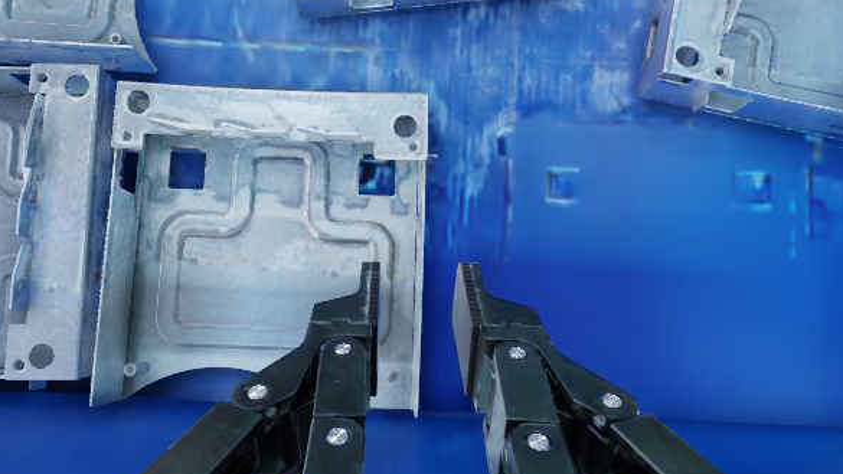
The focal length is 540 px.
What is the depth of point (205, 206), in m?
0.209
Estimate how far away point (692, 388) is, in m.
0.208
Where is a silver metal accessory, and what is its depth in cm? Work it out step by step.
Position in the image: (226, 296)
Edge pixels: (105, 244), (423, 257)
Size in the image = sqrt((423 - 105)**2 + (257 - 244)**2) = 318 px
Actual size ~ 11.4 cm
Depth = focal length * actual size / size in the image = 540 * 11.4 / 318 = 19.4 cm
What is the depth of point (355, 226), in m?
0.207
